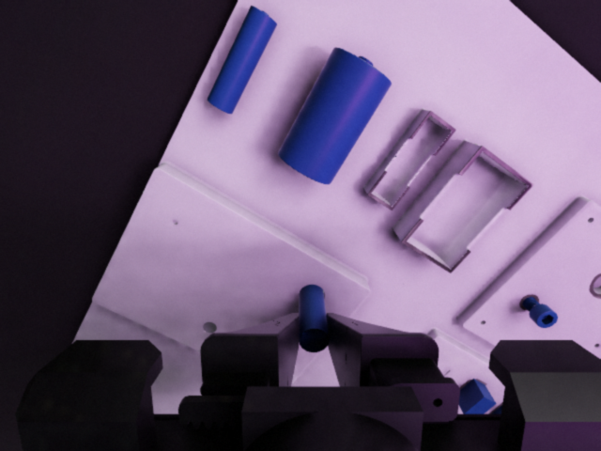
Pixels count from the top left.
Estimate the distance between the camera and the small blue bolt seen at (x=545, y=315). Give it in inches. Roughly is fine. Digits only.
8
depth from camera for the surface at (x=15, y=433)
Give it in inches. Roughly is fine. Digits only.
12
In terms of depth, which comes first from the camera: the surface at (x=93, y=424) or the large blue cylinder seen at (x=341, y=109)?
surface at (x=93, y=424)
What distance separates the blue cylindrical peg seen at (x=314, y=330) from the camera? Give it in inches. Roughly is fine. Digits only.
7
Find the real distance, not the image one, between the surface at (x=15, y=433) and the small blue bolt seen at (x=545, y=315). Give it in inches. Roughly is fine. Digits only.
17
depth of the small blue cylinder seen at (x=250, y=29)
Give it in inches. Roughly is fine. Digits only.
6
